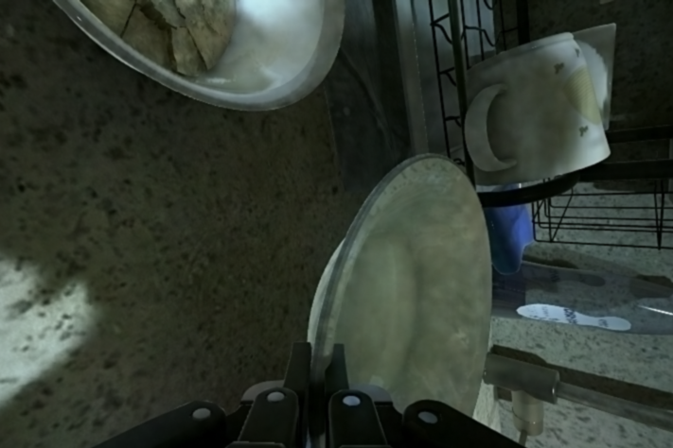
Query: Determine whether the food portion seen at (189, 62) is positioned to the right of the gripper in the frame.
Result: No.
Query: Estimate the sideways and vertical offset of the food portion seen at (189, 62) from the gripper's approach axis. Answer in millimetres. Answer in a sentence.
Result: Aligning the claw with the food portion seen at (189, 62) in the end effector's frame takes 66 millimetres to the left and 135 millimetres up.
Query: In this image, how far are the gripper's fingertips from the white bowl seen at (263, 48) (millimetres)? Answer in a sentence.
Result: The white bowl seen at (263, 48) lies roughly 167 millimetres from the fingertips.
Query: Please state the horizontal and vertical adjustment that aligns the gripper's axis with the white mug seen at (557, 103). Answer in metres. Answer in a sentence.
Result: The in-plane displacement from the gripper axis to the white mug seen at (557, 103) amounts to 0.172 metres to the right and 0.141 metres up.
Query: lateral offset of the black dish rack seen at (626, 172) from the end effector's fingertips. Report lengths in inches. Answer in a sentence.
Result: Compared with the fingertips, the black dish rack seen at (626, 172) sits off to the side by 9.4 inches to the right.
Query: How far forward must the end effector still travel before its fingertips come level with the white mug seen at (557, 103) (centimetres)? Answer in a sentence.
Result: Depth-wise, along the approach, the white mug seen at (557, 103) lies in front of the fingers by 12.4 centimetres.
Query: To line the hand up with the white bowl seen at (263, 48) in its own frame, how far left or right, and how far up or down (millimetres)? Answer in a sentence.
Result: The sideways and vertical offset from the gripper's axis to the white bowl seen at (263, 48) is 33 millimetres to the left and 151 millimetres up.
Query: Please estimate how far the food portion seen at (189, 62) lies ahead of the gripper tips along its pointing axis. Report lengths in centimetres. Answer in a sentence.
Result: Along the gripper's pointing direction, the food portion seen at (189, 62) lies ahead of the fingertips by 4.0 centimetres.
